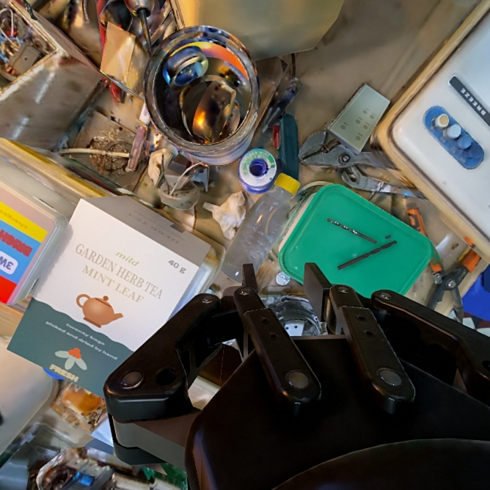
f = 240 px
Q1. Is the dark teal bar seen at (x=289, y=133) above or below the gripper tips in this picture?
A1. Above.

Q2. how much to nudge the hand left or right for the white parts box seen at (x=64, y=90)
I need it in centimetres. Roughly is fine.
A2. Left 23 centimetres.

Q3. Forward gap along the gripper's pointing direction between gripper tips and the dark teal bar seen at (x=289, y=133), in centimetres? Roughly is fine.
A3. ~20 centimetres.

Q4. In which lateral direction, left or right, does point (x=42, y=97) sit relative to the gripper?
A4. Left.

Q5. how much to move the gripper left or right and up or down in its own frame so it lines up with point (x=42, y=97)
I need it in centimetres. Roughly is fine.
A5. Left 24 centimetres, up 15 centimetres.

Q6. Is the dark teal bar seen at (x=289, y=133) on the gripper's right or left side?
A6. Right.

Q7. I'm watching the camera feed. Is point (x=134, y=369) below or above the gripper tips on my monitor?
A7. Below.

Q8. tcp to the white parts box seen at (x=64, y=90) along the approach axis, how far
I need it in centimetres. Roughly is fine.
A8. ~17 centimetres.

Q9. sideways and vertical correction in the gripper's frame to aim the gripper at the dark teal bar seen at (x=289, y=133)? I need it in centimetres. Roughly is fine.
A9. Right 5 centimetres, up 12 centimetres.

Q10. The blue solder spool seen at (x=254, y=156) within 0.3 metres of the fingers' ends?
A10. Yes.

